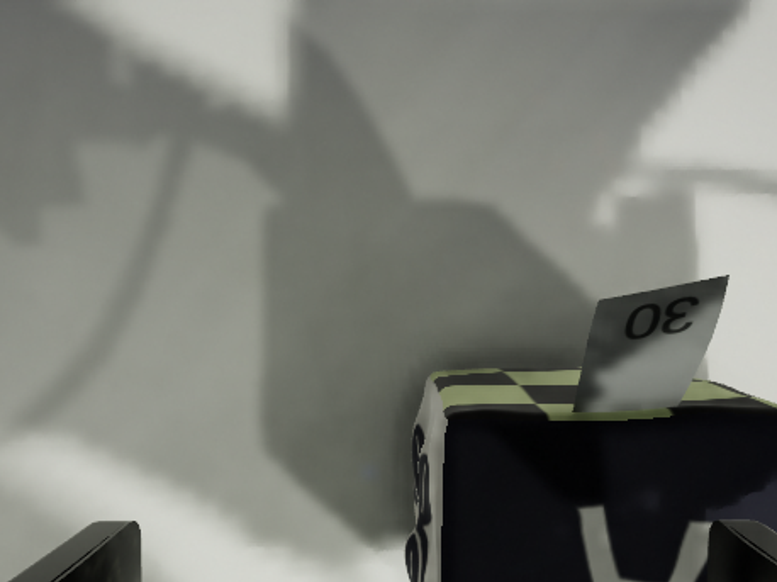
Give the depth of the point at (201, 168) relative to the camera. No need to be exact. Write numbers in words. Twenty centimetres.
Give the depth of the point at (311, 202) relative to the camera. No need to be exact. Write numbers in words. Twenty centimetres.
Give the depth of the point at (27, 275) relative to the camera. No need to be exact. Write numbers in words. Twenty centimetres.
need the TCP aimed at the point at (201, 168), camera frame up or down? Up.
